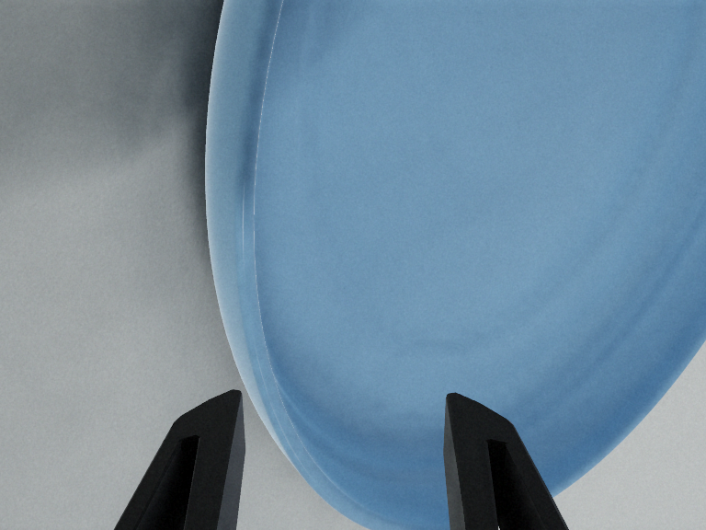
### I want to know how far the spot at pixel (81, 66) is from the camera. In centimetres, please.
15.2 centimetres

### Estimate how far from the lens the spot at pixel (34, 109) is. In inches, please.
5.9 inches

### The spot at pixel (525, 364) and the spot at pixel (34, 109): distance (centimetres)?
14.8 centimetres

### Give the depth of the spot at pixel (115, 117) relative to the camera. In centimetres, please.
16.0 centimetres

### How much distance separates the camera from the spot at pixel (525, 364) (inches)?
10.3 inches

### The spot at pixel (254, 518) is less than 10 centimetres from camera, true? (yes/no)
No

